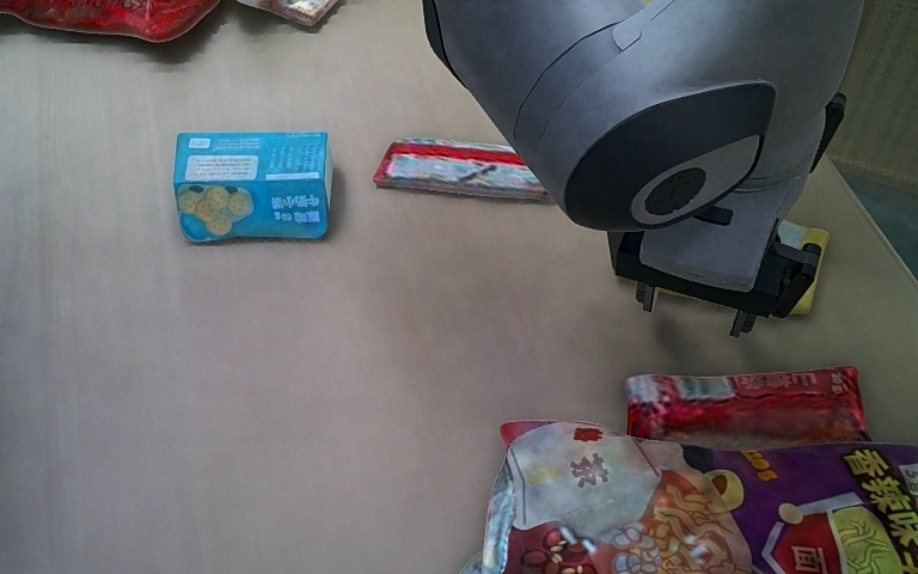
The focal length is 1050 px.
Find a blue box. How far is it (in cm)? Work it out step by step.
Position in the image: (271, 164)
Opposite edges: (173, 187), (331, 185)
Size in pixels = √((331 - 173)² + (187 - 185)²) = 158 px
Physical size ≈ 12.2 cm
Depth = focal length · physical size / size in pixels = 1050 · 12.2 / 158 = 81.1 cm
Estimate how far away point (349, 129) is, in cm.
91.1
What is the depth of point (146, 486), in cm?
69.0
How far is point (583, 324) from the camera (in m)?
0.773
